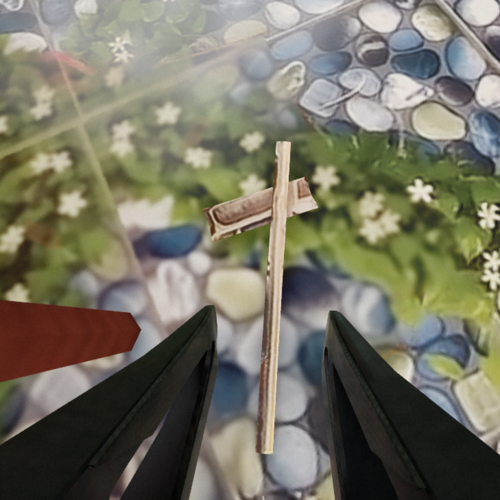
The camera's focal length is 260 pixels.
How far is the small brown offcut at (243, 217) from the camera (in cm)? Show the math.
Actual size: about 2.9 cm
Edges: (237, 198), (247, 230)
Apparent size = sqrt((247 - 237)^2 + (230 - 198)^2) = 34 px
Distance = focal length * actual size / apparent size = 260 * 2.9 / 34 = 22.2 cm
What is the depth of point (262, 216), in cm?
22.5
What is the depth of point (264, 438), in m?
0.189
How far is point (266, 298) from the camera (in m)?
0.206
